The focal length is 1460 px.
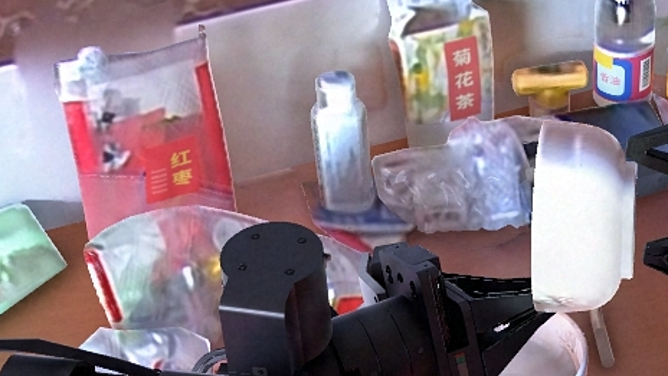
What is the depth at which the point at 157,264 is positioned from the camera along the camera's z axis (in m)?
1.054

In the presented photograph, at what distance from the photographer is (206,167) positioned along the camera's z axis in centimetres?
120.6

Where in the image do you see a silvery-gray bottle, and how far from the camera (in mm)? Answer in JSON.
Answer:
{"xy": [351, 169], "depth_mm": 1264}

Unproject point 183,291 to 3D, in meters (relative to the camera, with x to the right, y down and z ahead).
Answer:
(-0.110, 0.076, 1.075)

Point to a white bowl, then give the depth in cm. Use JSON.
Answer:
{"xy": [579, 225], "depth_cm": 81.6}

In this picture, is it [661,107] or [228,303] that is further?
[661,107]

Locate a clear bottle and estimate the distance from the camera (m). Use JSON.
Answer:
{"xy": [612, 69], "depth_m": 1.346}

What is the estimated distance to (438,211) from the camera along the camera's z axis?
1263mm

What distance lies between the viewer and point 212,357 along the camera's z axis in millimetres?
806

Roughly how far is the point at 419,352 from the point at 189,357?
24.6 cm

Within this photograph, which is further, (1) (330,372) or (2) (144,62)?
(2) (144,62)

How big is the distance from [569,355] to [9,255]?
0.486 metres

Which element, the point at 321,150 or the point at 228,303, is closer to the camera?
the point at 228,303

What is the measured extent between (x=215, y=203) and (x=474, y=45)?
273mm

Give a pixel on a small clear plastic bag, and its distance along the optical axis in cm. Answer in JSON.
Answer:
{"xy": [448, 189], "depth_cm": 125.5}

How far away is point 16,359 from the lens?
1.924 ft

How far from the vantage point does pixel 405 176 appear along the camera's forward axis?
1.266 meters

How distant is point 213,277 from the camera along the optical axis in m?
1.085

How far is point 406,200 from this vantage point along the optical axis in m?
1.262

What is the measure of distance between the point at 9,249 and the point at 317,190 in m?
0.276

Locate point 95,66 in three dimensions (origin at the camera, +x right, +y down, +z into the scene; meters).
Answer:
(-0.185, -0.094, 1.133)
